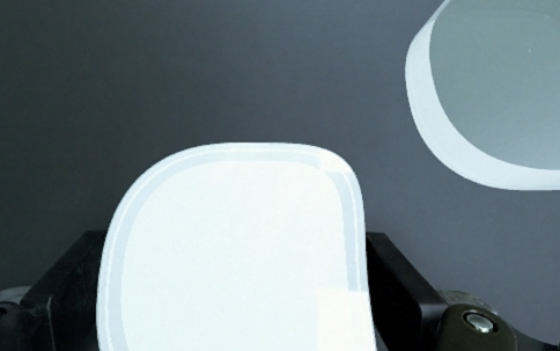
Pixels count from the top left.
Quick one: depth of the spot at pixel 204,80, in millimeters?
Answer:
142 millimeters
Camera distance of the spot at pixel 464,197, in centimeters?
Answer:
14.5 centimeters
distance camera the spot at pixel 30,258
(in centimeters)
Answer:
11.8 centimeters
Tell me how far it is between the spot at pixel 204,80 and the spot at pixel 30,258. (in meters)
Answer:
0.094 meters
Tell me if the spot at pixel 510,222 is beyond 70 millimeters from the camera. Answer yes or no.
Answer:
yes
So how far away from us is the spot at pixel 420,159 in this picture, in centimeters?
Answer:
14.6 centimeters
